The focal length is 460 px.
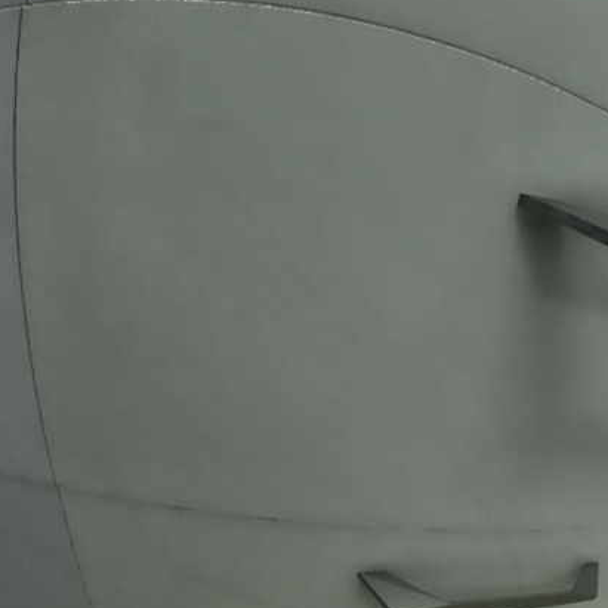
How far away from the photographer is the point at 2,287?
0.432ft

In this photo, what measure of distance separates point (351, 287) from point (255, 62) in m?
0.071

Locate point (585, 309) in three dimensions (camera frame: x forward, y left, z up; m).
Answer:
(0.148, -0.103, 0.001)

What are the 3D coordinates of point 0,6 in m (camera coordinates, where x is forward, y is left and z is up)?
(0.096, 0.085, 0.093)

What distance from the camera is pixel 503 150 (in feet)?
0.406

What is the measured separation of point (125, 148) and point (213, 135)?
2.5 centimetres

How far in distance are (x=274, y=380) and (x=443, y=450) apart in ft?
0.249

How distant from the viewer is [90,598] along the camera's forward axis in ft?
0.719

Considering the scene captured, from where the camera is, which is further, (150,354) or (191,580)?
(191,580)

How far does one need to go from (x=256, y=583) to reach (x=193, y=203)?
19.7 cm

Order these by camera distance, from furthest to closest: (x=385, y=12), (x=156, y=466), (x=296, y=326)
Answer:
(x=156, y=466) → (x=296, y=326) → (x=385, y=12)

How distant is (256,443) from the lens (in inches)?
6.49

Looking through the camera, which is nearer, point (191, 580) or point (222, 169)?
point (222, 169)

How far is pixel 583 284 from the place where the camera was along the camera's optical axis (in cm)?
14.3

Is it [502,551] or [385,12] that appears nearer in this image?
[385,12]

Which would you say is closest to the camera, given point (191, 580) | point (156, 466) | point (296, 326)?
point (296, 326)

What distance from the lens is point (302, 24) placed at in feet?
0.351

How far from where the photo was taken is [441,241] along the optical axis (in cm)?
13.5

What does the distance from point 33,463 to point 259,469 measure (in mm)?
101

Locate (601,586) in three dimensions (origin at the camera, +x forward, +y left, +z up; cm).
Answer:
(25.2, -23.6, -20.2)

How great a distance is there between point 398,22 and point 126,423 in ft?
0.530

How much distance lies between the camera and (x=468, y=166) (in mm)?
126

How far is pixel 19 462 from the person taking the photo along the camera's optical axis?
0.543 feet
